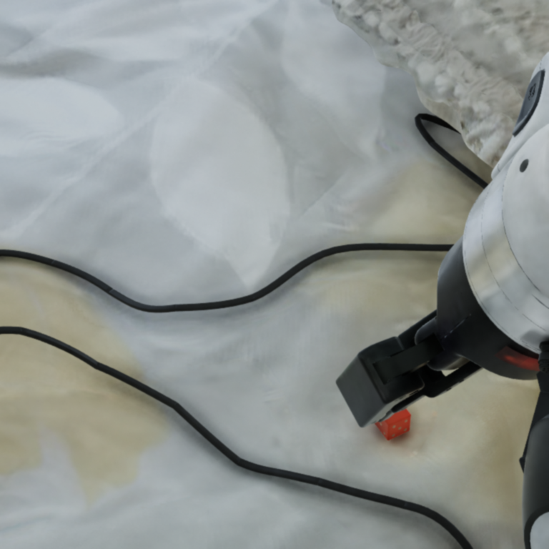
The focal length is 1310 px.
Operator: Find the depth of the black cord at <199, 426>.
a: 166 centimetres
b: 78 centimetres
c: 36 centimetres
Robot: b
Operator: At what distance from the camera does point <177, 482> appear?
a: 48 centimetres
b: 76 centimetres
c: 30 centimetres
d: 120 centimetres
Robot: b
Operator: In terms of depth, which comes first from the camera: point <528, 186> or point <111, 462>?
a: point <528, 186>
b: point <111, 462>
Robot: a
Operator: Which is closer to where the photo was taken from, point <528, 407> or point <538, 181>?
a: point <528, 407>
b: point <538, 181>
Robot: b
